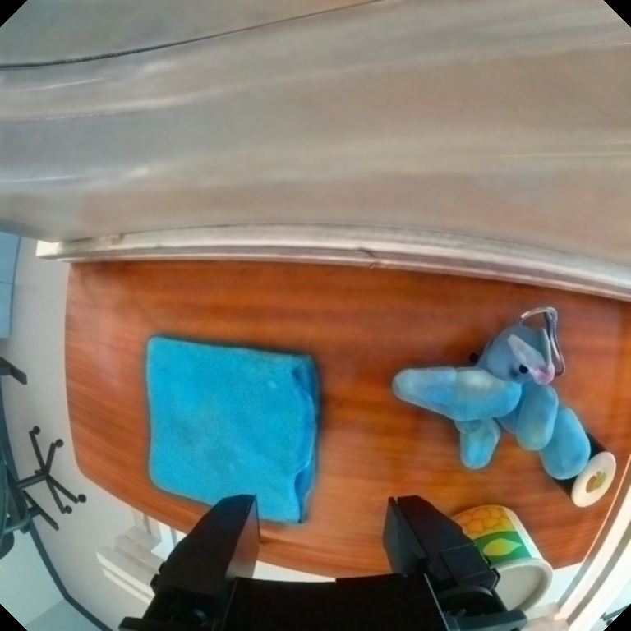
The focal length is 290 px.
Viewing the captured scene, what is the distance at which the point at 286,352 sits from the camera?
15.2cm

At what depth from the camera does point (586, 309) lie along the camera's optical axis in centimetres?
11.8

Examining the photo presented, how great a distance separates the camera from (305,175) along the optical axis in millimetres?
68

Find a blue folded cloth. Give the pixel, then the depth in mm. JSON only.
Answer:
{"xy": [218, 424], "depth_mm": 152}

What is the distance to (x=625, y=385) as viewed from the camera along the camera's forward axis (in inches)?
4.25

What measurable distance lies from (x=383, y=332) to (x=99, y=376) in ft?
0.688

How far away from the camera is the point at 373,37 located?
4.4cm

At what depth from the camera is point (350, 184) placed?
0.071 metres

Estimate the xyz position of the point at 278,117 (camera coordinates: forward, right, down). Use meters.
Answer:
(0.064, -0.010, -0.051)

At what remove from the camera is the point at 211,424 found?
153 mm

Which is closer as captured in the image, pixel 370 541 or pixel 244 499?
pixel 244 499

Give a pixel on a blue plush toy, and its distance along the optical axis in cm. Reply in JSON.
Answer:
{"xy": [526, 375], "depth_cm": 9.1}

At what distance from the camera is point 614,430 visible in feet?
0.354

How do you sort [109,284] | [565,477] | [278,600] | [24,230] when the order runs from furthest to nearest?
1. [109,284]
2. [24,230]
3. [565,477]
4. [278,600]

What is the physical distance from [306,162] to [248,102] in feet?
0.090

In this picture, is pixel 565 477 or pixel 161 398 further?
pixel 161 398

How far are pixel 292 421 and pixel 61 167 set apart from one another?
149 millimetres

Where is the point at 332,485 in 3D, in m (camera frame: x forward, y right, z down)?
(0.145, 0.009, 0.095)

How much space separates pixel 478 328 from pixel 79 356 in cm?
28.6
